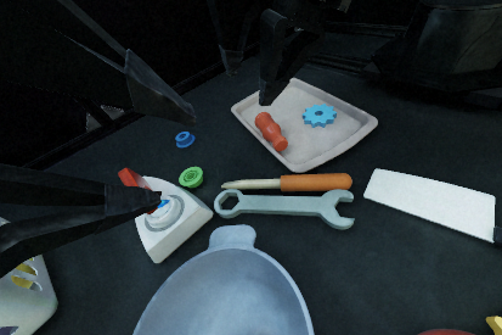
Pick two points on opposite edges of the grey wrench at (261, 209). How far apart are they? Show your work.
Real size ≈ 13.8 cm
Endpoints: (215, 209), (336, 209)
Apparent size = 336 − 215 = 121 px
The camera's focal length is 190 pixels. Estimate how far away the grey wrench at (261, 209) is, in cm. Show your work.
Distance = focal length × real size / apparent size = 190 × 13.8 / 121 = 21.7 cm
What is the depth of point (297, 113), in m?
0.33
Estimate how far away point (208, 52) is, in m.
0.48
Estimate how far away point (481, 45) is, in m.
0.24
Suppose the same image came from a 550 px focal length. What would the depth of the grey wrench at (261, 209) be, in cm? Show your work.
Distance = focal length × real size / apparent size = 550 × 13.8 / 121 = 62.7 cm
